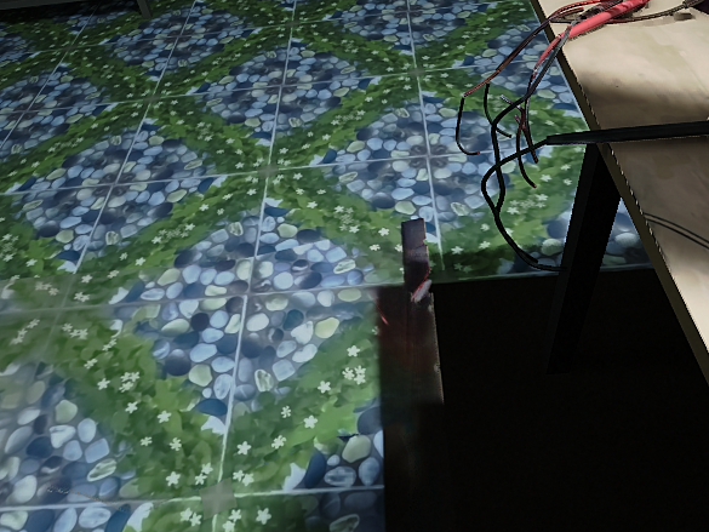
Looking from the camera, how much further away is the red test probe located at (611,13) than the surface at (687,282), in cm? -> 15.8cm
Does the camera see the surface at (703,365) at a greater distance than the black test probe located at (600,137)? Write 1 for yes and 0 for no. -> 0
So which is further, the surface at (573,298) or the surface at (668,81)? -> the surface at (573,298)
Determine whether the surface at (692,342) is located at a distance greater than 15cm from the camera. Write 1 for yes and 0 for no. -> 1
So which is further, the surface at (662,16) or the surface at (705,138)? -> the surface at (662,16)
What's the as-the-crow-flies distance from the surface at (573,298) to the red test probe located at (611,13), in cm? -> 50.3cm
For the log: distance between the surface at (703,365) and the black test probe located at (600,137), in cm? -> 14.6cm
